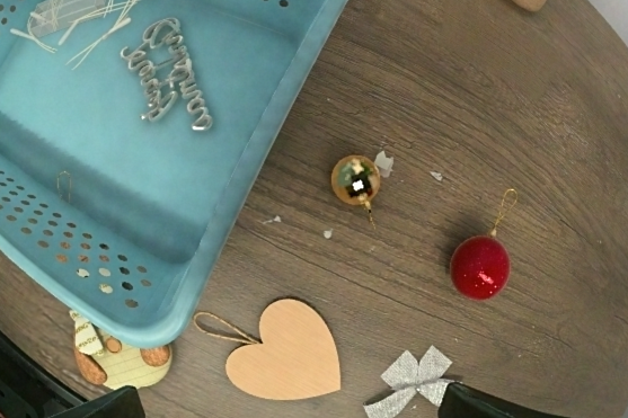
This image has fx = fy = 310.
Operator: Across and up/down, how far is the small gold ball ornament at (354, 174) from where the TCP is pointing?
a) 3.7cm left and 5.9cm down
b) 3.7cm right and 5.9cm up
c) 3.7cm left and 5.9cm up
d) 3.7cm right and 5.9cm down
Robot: b)
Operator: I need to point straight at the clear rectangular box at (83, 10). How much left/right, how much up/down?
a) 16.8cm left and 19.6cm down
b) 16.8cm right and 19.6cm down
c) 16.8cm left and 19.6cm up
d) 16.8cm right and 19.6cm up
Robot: c)
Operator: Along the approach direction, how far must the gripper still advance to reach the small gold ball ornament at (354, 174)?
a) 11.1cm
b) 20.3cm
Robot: a)
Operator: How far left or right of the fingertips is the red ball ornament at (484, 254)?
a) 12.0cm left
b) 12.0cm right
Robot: b)
